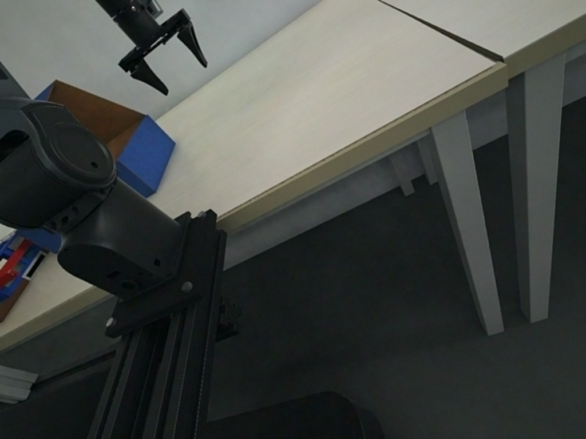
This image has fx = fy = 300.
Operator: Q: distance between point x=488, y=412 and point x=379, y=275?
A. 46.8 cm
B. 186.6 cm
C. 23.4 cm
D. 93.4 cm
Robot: A
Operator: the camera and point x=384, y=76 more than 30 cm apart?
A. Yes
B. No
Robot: A
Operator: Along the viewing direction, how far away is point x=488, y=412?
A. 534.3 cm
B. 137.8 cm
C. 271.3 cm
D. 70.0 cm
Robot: D
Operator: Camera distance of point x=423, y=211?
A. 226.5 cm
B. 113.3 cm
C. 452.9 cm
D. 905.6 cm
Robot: B
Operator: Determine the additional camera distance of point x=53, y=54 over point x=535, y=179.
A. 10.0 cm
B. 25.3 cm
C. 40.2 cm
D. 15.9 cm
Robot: C
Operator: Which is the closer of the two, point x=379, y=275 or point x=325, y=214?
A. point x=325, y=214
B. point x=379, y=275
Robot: B
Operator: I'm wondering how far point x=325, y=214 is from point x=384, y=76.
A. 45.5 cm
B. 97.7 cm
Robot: B
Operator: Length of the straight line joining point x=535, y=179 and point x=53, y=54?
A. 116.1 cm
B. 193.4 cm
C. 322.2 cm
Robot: A
